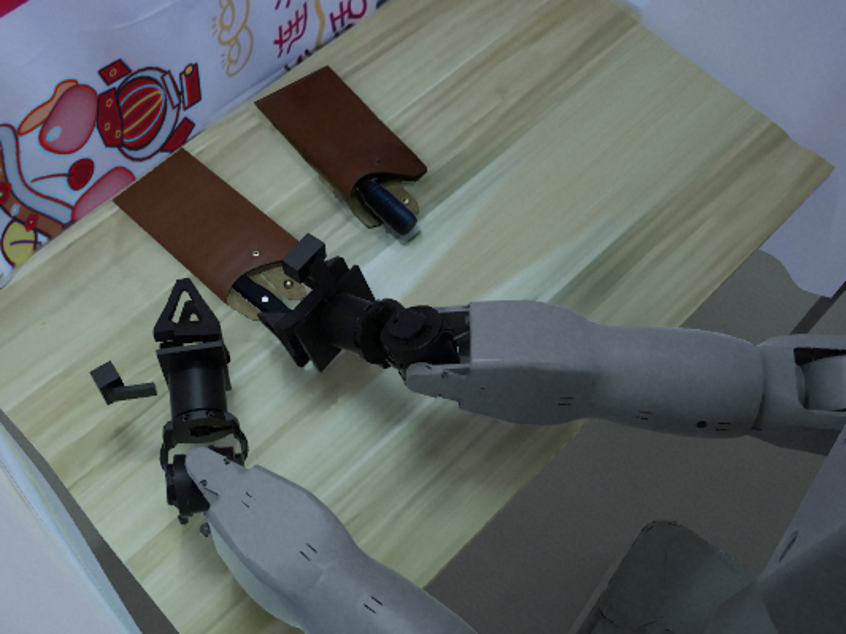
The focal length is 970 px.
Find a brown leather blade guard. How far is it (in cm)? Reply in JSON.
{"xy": [183, 226], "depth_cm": 118.8}
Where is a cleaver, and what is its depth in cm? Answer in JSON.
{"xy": [259, 299], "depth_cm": 113.6}
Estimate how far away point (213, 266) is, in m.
1.158
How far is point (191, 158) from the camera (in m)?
1.245
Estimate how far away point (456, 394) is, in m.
0.926
